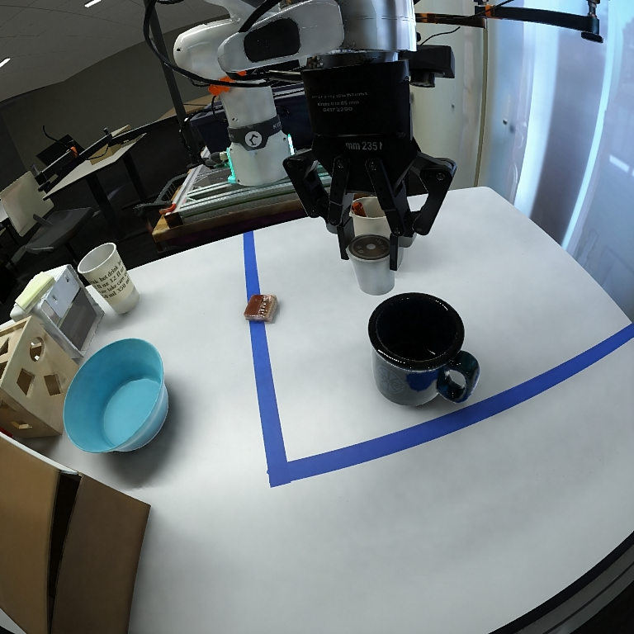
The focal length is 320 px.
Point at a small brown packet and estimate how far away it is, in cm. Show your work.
Position in the image: (267, 305)
Edge pixels: (246, 306), (275, 309)
Span in pixels = sqrt((275 - 246)**2 + (309 - 306)**2) = 29 px
Real span ~ 4.6 cm
Distance = focal length * real span / span in pixels = 320 * 4.6 / 29 = 50.8 cm
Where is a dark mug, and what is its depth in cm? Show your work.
Position in the image: (400, 372)
Edge pixels: (370, 352), (462, 345)
Span in pixels = sqrt((462 - 370)**2 + (352 - 345)**2) = 92 px
Real span ~ 9.7 cm
Distance = focal length * real span / span in pixels = 320 * 9.7 / 92 = 33.7 cm
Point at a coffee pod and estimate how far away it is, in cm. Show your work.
Position in the image: (362, 251)
Edge pixels: (366, 233), (375, 295)
Span in pixels = sqrt((375 - 366)**2 + (295 - 233)**2) = 63 px
Real span ~ 6.0 cm
Distance = focal length * real span / span in pixels = 320 * 6.0 / 63 = 30.5 cm
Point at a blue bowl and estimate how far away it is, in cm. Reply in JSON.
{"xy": [129, 410], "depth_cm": 39.8}
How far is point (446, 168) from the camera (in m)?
0.188
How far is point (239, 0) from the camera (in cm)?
37.1
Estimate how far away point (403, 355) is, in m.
0.394
